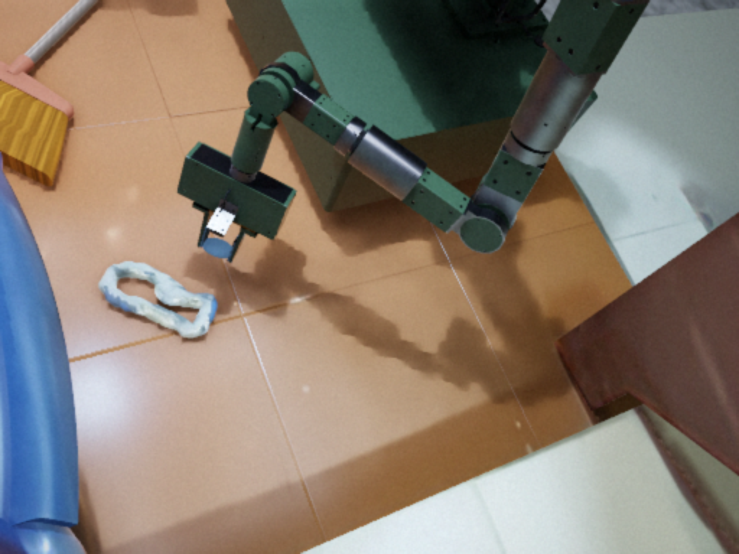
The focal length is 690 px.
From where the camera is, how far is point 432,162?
119.0cm

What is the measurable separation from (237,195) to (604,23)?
51.8cm

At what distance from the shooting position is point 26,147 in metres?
1.089

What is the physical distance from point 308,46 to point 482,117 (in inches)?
12.09

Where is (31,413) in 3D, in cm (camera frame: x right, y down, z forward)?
(-27.8, 11.2, 56.4)

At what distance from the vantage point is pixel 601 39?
0.702 m

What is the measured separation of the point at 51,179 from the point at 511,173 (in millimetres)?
718

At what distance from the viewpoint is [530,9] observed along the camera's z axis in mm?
1287

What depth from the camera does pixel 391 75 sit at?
112.2 cm

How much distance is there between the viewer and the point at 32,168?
42.49 inches

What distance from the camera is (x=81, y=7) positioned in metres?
1.260

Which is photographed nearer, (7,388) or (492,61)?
(7,388)

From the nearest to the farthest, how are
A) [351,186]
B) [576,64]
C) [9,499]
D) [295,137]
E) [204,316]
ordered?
[9,499], [576,64], [204,316], [351,186], [295,137]

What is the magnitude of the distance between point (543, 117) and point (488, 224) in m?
0.165

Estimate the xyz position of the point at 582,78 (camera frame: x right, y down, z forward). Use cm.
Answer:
(23.1, -21.6, 74.7)

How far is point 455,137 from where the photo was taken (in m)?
1.143

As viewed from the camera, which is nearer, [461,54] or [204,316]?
[204,316]
